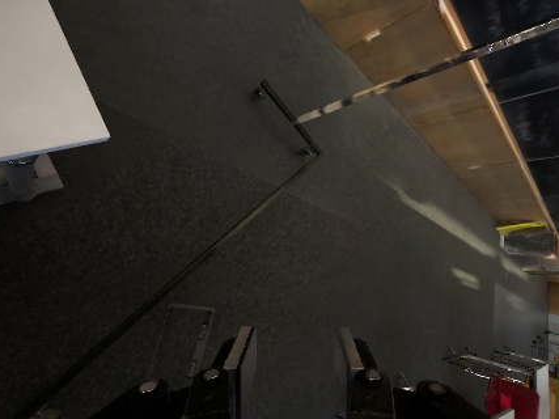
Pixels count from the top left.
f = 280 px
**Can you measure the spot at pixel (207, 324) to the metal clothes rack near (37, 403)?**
Around 559 millimetres.

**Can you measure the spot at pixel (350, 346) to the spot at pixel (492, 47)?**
Around 1008 millimetres.

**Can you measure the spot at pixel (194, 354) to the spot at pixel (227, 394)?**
Around 1282 millimetres.

